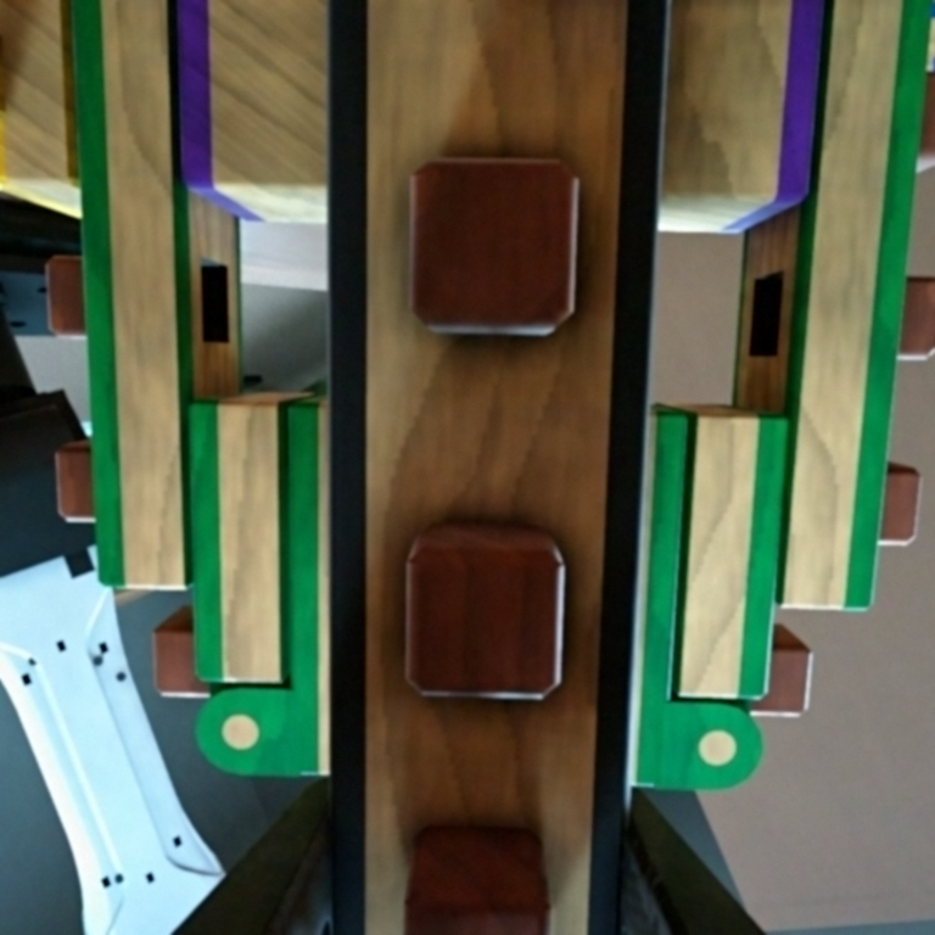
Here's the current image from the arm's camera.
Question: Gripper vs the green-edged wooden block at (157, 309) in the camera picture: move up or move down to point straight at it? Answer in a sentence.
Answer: In this camera frame, the fingers aim at the green-edged wooden block at (157, 309) once they move up.

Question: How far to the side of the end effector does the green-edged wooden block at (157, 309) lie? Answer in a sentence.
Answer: The side-to-side move that centers the gripper on the green-edged wooden block at (157, 309) is 5 centimetres to the left.

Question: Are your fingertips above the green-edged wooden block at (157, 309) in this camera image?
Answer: No.

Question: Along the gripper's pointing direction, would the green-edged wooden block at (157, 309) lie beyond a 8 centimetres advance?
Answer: No.

